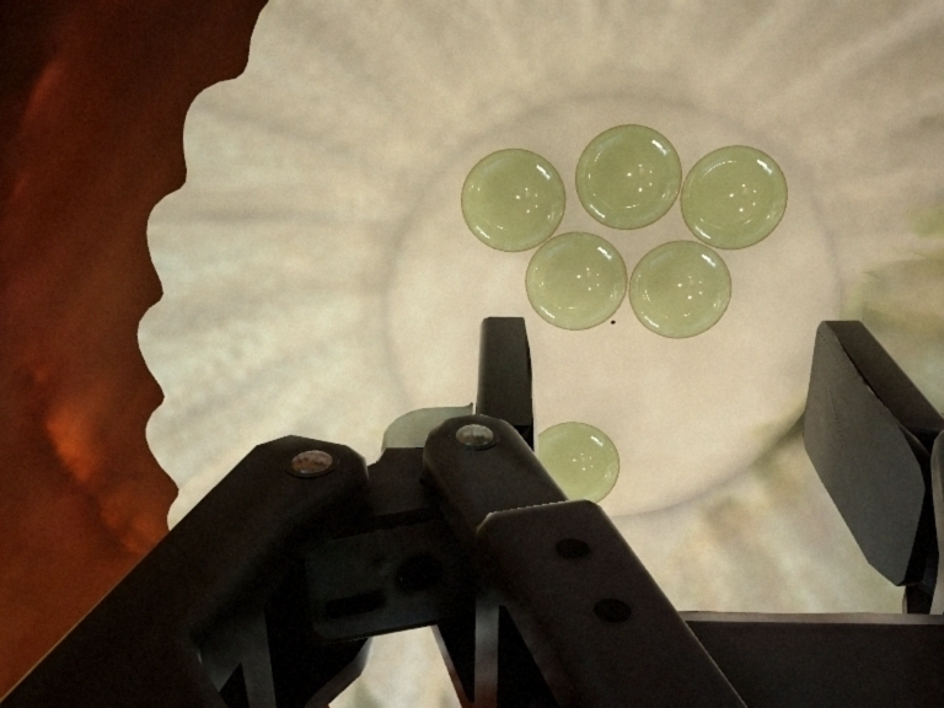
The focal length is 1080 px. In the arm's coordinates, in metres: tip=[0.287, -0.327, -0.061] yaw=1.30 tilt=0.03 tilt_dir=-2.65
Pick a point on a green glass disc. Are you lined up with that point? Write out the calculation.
Green glass disc: pixel (729, 210)
Going straight down, the gripper lands at: (639, 300)
Offset right in the picture ≈ 0.014 m
Offset up in the picture ≈ 0.017 m
Picture right, in the arm's axes = (cos(yaw), sin(yaw)) = (cos(1.30), sin(1.30)) = (0.267, 0.964)
Picture up, in the arm's axes = (-sin(yaw), cos(yaw)) = (-0.964, 0.267)
Move = offset right × picture right + offset up × picture up = 0.014 × (0.267, 0.964) + 0.017 × (-0.964, 0.267) = (-0.013, 0.018) m
Target = tip + move = (0.287, -0.327) + (-0.013, 0.018) = (0.274, -0.309) m
Length of the move = √((-0.013)² + 0.018²) = 0.022 m
Lined up (within 0.02 m)? 0.022 ≥ 0.02, so no
